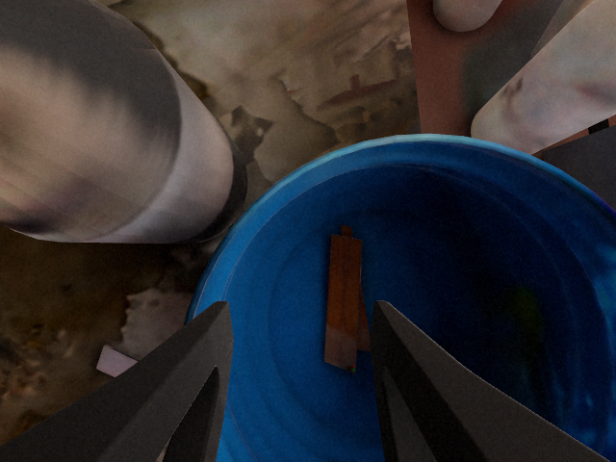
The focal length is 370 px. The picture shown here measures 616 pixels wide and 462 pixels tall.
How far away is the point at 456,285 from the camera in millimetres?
259

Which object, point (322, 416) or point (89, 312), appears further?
point (89, 312)

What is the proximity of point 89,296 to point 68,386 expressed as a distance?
0.227 feet

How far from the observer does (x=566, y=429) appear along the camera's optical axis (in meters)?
0.187

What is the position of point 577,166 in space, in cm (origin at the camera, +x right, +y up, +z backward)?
(20.8, 5.0, -28.1)

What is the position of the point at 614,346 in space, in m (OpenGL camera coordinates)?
(0.131, -0.050, -0.156)

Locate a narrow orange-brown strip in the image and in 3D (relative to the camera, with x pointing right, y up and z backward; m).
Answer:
(362, 345), at (0.038, -0.080, -0.256)

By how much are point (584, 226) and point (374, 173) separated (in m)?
0.111

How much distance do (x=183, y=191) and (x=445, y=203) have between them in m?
0.168

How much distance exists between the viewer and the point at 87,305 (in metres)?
0.281

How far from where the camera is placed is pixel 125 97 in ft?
0.391

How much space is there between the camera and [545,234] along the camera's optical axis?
184 mm

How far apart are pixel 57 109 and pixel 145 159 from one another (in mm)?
32

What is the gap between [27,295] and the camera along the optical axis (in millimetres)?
285

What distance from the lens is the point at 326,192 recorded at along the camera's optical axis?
24.2 centimetres

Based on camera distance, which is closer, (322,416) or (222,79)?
(322,416)

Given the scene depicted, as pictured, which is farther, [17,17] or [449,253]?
[449,253]

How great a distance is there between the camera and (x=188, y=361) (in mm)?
59
